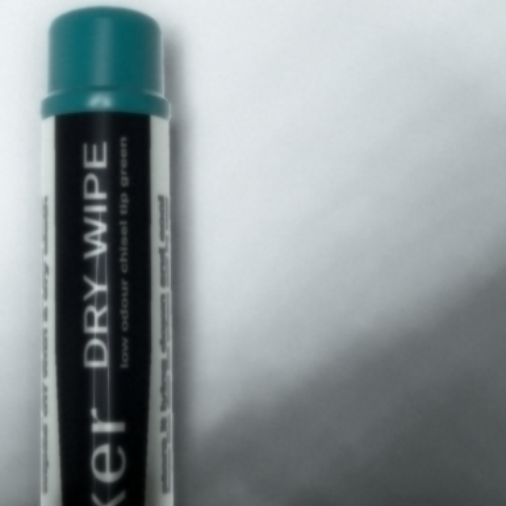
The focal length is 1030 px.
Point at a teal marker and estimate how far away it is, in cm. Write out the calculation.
Pixel: (112, 149)
Edge pixels: (40, 328), (172, 327)
Apparent span = sqrt((172 - 40)^2 + (328 - 327)^2) = 132 px
True span ≈ 1.6 cm
Depth = focal length * true span / apparent span = 1030 * 1.6 / 132 = 12.5 cm
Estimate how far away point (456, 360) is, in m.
0.13
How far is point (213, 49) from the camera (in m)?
0.14
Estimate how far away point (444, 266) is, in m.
0.14
